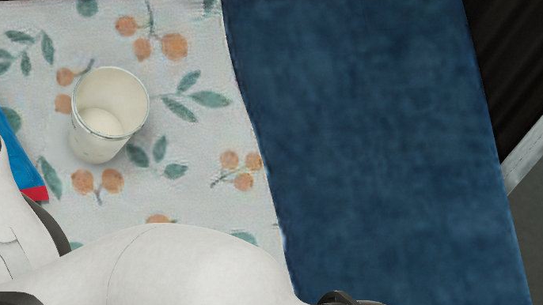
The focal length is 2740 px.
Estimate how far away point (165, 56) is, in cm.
264.8
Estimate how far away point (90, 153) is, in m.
2.56
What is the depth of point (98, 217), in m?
2.56
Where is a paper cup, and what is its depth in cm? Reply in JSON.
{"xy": [119, 102], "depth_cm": 257.7}
